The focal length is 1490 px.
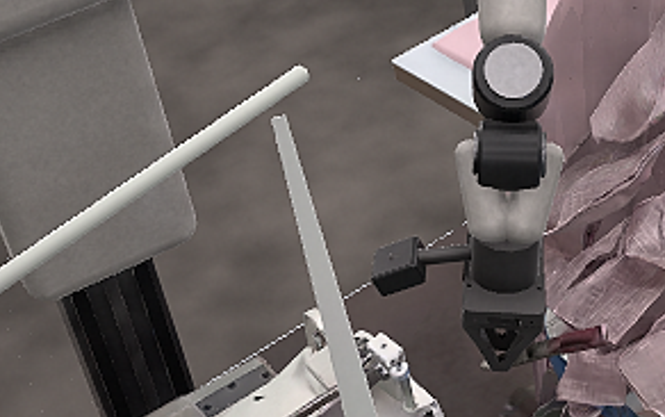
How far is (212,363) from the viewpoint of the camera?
104.72 inches

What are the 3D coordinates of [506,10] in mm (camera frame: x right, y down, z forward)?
(138, -157, 1175)

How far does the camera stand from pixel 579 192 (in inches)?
58.16

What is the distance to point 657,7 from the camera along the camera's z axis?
1404 millimetres

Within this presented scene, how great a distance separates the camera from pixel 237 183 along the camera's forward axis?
3.074 metres

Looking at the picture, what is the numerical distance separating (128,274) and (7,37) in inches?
16.30

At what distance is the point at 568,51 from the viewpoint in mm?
1523

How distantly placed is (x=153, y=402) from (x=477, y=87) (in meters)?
0.633

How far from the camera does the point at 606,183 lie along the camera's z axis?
4.778ft

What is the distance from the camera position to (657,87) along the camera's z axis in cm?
141.7

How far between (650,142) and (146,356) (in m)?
0.577

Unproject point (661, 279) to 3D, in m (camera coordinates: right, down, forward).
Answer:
(0.307, 0.066, 1.394)

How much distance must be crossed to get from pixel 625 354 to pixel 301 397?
37.3cm

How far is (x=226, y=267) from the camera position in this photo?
2.864 m

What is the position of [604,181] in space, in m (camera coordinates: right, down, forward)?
(0.267, -0.027, 1.463)

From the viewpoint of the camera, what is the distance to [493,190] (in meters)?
1.195
